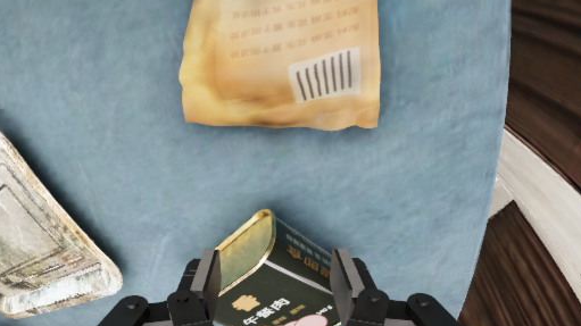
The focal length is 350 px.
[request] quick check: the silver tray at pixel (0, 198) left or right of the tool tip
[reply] left
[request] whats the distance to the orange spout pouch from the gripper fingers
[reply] 4.9 in
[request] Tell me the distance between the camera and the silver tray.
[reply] 9.6 in
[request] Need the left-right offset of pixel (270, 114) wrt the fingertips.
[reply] 0.1 in to the left
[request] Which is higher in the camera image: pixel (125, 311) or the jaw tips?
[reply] the jaw tips
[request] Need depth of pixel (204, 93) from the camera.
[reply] 7.6 in
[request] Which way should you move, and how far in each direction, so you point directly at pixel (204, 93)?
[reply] 1.6 in to the left and 3.1 in up
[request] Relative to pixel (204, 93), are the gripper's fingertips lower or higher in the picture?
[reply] lower
